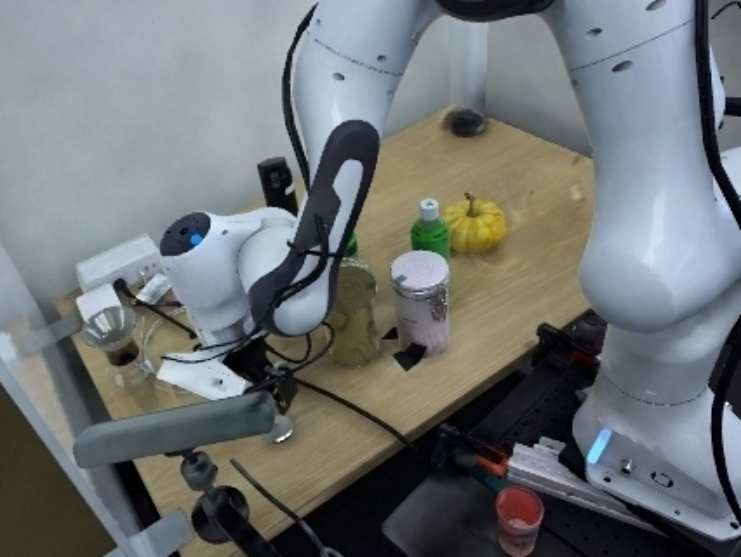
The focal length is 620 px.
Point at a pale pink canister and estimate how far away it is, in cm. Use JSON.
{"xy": [423, 322], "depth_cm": 100.9}
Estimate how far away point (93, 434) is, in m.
0.538
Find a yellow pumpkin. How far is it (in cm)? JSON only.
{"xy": [475, 218], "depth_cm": 122.5}
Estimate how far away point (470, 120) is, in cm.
156.7
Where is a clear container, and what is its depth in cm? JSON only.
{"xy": [134, 397], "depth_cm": 92.7}
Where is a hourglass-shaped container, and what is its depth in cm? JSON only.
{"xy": [113, 333], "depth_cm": 92.6}
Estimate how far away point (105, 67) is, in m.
1.270
